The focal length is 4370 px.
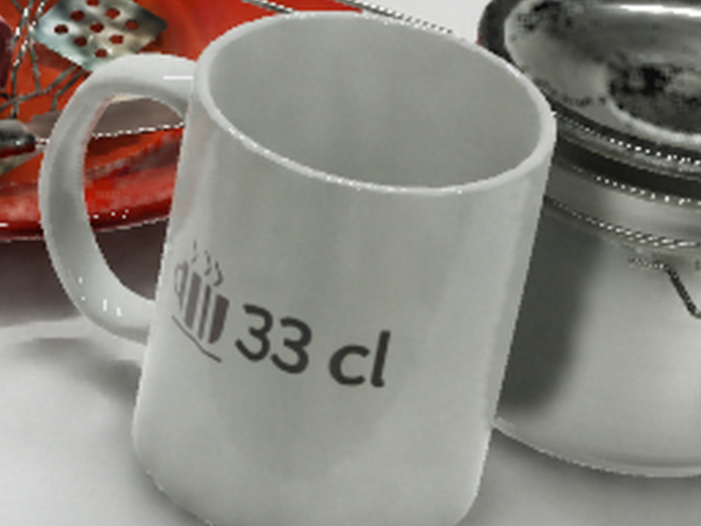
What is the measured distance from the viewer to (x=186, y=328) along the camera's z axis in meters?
0.976

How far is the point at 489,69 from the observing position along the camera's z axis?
0.996 m

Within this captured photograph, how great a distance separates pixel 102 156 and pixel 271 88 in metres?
0.121

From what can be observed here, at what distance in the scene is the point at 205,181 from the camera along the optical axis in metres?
0.958

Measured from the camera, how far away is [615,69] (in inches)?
40.93

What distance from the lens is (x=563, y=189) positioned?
1003mm

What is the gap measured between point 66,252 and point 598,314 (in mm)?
126

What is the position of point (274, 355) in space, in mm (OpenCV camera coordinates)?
(-17, 20, 961)

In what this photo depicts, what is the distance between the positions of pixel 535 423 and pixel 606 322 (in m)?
0.034

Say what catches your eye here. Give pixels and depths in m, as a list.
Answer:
- white mug (298, 393): 0.964 m

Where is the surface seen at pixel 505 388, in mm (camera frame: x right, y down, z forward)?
(37, 30, 1034)

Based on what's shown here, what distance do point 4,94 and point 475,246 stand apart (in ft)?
0.707

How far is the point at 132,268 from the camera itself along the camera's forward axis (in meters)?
1.077

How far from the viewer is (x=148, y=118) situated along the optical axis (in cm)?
108.9

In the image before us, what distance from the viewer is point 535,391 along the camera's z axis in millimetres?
1029
